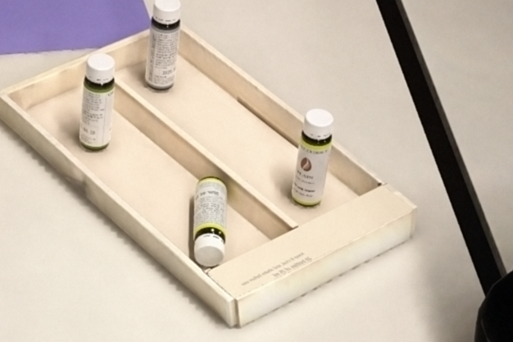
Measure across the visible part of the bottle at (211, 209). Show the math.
Real size ≈ 2.4 cm
Edges: (194, 209), (226, 210)
Apparent size = √((226 − 194)² + (210 − 209)²) = 32 px
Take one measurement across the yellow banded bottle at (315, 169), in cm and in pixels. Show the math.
Real size ≈ 2.3 cm
Edges: (295, 166), (326, 171)
Apparent size = √((326 − 295)² + (171 − 166)²) = 31 px
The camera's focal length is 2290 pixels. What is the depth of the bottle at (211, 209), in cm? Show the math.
Depth = focal length × real size ÷ apparent size = 2290 × 2.4 ÷ 32 = 171.8 cm
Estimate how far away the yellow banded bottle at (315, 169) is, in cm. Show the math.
Depth = focal length × real size ÷ apparent size = 2290 × 2.3 ÷ 31 = 169.9 cm
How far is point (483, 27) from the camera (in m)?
1.918
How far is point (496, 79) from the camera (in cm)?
186.4
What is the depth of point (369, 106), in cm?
182.2
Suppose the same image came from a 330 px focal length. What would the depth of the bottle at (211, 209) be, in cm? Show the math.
Depth = focal length × real size ÷ apparent size = 330 × 2.4 ÷ 32 = 24.8 cm
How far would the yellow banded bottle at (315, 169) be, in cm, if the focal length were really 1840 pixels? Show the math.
Depth = focal length × real size ÷ apparent size = 1840 × 2.3 ÷ 31 = 136.5 cm
